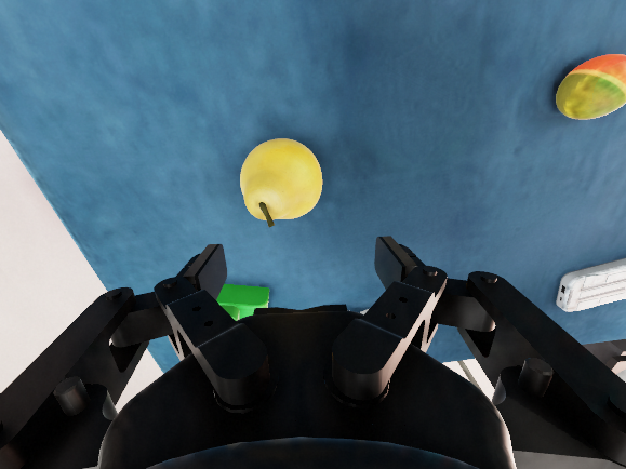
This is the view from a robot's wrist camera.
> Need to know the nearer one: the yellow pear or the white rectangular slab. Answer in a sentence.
The yellow pear is nearer the lens.
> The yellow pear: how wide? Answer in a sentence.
I'd put it at 6.9 cm.
